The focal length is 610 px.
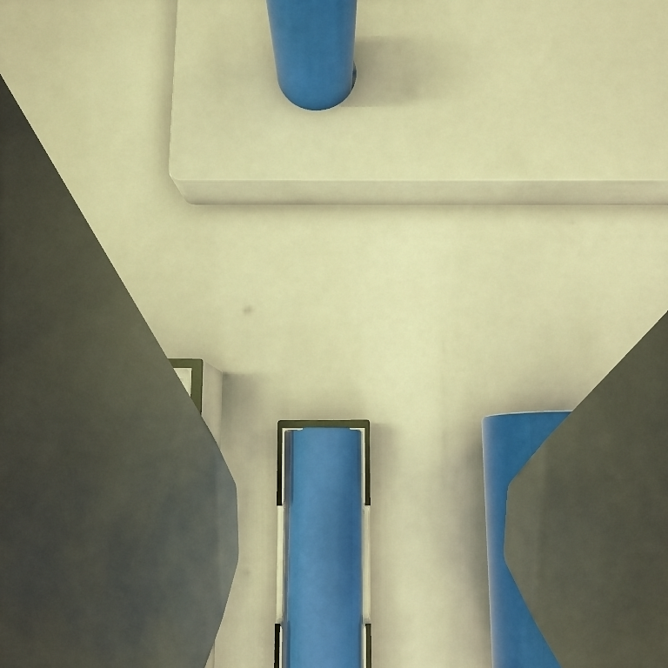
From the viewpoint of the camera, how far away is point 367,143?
5.10 inches

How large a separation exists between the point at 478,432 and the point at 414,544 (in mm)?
28

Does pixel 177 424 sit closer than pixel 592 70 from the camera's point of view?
Yes

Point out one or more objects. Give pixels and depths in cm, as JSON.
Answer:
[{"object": "thin blue rod", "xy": [318, 631], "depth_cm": 11.2}]

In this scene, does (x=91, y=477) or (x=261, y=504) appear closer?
(x=91, y=477)

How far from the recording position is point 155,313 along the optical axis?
5.38 inches

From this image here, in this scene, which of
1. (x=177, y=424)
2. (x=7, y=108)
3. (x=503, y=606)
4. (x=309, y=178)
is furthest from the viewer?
(x=309, y=178)

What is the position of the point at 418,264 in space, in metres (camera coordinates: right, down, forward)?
(0.019, -0.016, 0.139)

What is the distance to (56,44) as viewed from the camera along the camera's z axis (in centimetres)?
14.8

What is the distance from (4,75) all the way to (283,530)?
125mm

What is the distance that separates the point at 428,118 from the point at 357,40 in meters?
0.024

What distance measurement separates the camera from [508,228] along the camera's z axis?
141 mm

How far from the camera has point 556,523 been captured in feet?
0.224

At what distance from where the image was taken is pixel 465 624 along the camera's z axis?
0.126 metres

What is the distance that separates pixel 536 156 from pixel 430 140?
0.023 m

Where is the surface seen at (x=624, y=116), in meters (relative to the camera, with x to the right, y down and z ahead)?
(0.063, -0.047, 0.131)

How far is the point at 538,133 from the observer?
13.0 cm

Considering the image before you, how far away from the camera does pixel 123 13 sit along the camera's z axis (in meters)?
0.150
